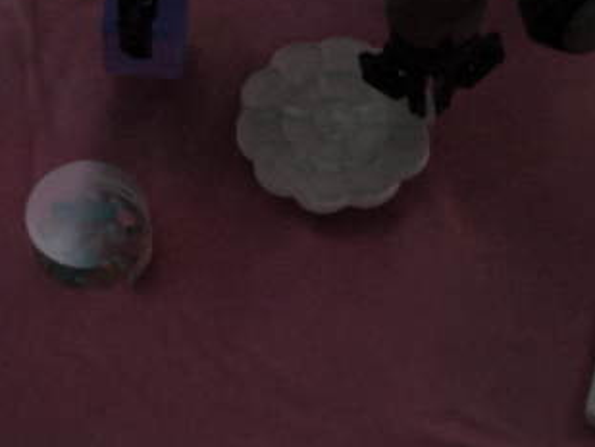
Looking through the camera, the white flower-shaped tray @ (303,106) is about 3.32 meters away.
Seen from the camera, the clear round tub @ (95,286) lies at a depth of 3.25 meters.
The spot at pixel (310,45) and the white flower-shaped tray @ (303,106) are 0.06 meters apart.
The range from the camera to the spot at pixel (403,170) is 3.29 meters.
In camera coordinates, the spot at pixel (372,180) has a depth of 3.29 meters.
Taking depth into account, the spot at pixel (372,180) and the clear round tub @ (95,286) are 0.26 meters apart.
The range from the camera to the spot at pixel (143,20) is 3.20 meters.
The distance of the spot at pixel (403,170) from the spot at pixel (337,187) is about 0.06 meters.
